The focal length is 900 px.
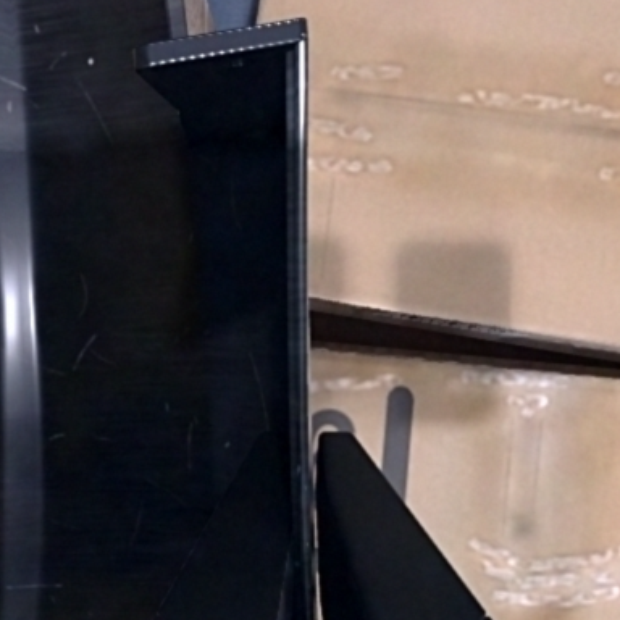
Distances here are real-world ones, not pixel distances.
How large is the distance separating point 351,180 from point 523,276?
75 millimetres

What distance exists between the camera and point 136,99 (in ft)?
0.390

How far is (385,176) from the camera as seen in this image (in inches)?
13.67

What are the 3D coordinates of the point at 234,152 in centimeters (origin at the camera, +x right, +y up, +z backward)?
(-1.0, 1.9, -11.5)

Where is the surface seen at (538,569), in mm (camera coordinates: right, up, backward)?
(92, -104, -360)

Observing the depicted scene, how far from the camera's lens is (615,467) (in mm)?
361

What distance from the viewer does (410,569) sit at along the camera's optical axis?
0.084 m

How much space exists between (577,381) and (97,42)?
284 millimetres

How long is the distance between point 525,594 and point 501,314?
11.4 cm

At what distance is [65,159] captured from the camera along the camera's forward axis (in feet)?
0.399

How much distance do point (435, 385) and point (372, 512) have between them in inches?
10.63

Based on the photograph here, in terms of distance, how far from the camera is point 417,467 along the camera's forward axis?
35.7cm

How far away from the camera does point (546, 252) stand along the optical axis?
35.0 centimetres

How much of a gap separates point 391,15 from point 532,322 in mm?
126

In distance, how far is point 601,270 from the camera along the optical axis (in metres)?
0.352

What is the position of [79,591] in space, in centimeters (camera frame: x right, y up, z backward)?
(-3.4, -4.2, -12.8)

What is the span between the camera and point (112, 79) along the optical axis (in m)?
0.119

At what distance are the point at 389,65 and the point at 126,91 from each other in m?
0.242
